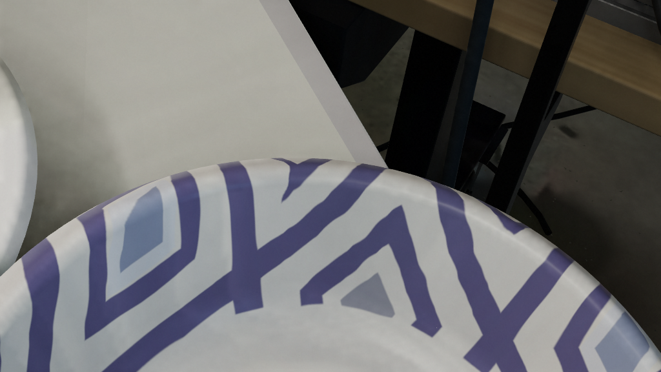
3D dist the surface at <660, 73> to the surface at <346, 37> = 7 inches
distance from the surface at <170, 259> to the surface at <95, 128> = 4 inches
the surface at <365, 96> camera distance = 62 inches
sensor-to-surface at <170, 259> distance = 8 inches
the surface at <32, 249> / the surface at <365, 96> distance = 56 inches
